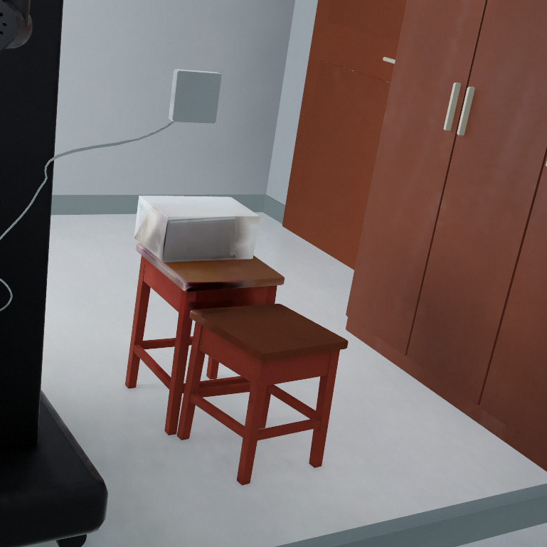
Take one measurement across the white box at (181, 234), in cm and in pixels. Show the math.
True size ≈ 37.9 cm
Endpoints: (135, 226), (254, 247)
Size in the image = √((254 - 135)² + (247 - 226)²) = 121 px
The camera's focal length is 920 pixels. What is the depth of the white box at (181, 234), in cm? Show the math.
Distance = focal length × true size / size in the image = 920 × 37.9 / 121 = 288.2 cm
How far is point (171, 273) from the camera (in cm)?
267.2
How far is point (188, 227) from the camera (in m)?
2.740
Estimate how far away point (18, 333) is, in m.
2.063
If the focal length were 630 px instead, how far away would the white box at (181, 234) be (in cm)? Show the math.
Distance = focal length × true size / size in the image = 630 × 37.9 / 121 = 197.3 cm
